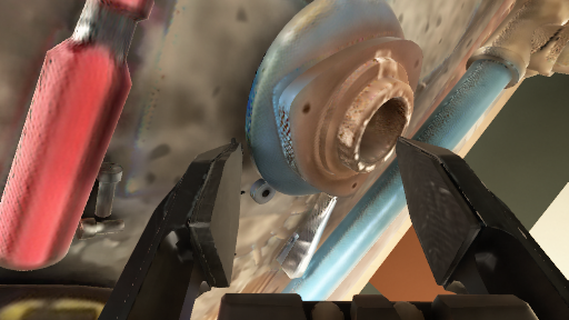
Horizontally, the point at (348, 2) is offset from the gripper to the right.
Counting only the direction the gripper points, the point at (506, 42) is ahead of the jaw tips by 112 millimetres.
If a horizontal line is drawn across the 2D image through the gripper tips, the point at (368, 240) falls below it.
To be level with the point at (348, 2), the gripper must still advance 27 millimetres.
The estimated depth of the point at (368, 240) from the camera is 190 millimetres.
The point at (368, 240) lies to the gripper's right.
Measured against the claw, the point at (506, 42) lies right.
